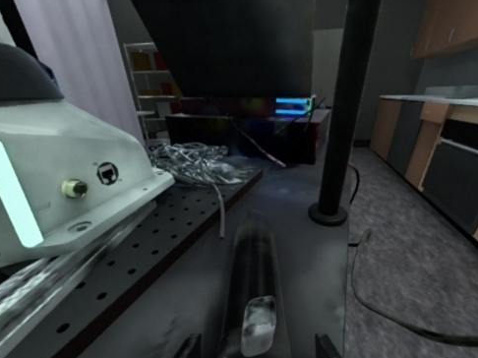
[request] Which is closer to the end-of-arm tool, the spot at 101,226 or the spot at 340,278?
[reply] closer: the spot at 340,278
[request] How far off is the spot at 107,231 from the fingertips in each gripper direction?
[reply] Shift 5.5 inches left, 2.7 inches up and 2.1 inches forward.
